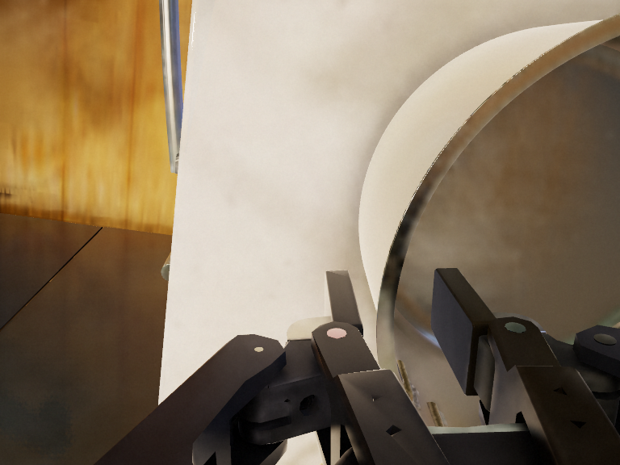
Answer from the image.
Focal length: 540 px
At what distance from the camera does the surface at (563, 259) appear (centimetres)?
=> 25.5cm
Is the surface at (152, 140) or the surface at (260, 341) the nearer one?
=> the surface at (260, 341)
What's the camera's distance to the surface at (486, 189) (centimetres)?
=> 24.3cm
